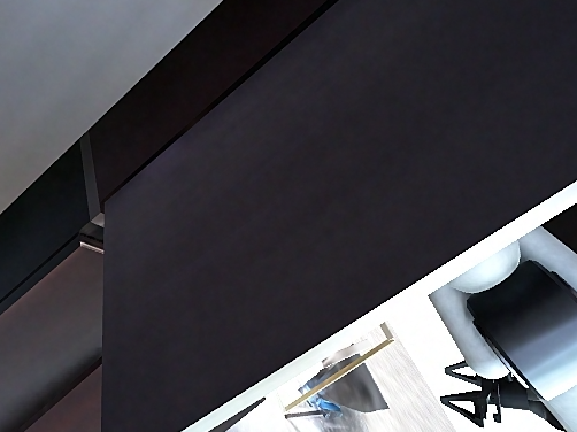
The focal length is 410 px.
### Tell me the distance between the camera and the thin tan strip at column 358, row 363. Spell it out.
one hundred ninety-two centimetres

### Measured from the camera, is the surface at column 299, row 344 farther than the surface at column 382, row 84?
no

### Any idea how far the thin tan strip at column 358, row 363 is from the surface at column 382, row 84? Spell it out.
one hundred eighty-three centimetres

### How far is the surface at column 149, row 310 to the surface at column 431, row 216? Spell it out.
twenty-one centimetres

### Ranking the surface at column 494, row 156 and the surface at column 149, row 310 by distance from the camera, which comes out farther?
the surface at column 149, row 310

### Let me know the depth of the surface at column 456, row 36. Spell it out.
twenty-six centimetres

